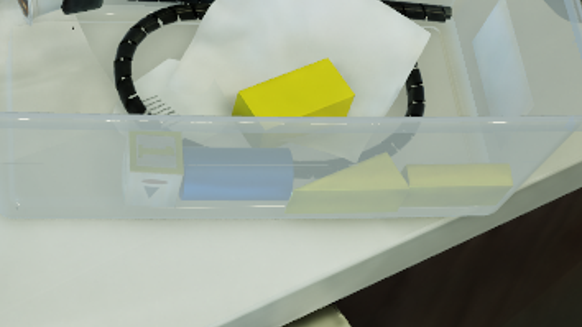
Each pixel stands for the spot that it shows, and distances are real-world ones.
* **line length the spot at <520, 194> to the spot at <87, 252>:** 10 inches.
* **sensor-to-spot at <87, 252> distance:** 30 inches.
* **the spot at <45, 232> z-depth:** 30 inches.
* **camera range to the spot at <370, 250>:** 32 inches.
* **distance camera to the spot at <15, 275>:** 29 inches.
